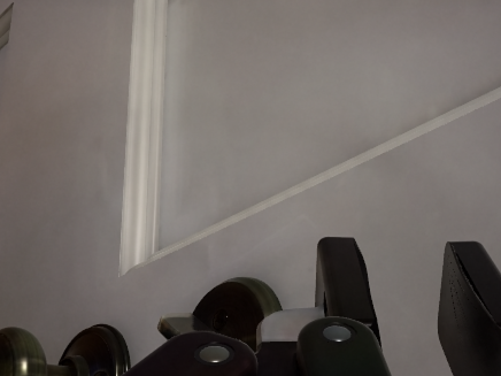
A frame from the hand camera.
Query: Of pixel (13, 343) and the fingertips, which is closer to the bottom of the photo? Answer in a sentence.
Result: Pixel (13, 343) is nearer the bottom of the photo than the fingertips.
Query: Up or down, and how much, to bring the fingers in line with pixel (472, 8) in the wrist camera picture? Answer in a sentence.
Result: In the end effector frame, the vertical misalignment between the approach axis and pixel (472, 8) is 29 mm up.
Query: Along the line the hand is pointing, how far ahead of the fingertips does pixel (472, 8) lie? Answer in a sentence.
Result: Along the tool axis, pixel (472, 8) sits beyond the tool tip by 190 mm.
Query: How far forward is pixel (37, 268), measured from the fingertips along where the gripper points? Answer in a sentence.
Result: Projected onto the approach axis, the distance from the fingertips to pixel (37, 268) comes to 329 mm.
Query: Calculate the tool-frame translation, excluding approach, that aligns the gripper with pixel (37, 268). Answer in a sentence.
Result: In gripper coordinates, pointing the fingers straight at pixel (37, 268) calls for a shift of 162 mm left and 148 mm down.
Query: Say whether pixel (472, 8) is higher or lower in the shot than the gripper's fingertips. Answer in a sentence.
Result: Pixel (472, 8) is higher in the shot.
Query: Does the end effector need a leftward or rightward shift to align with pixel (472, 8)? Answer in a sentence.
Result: Relative to the end effector, pixel (472, 8) falls on the right.
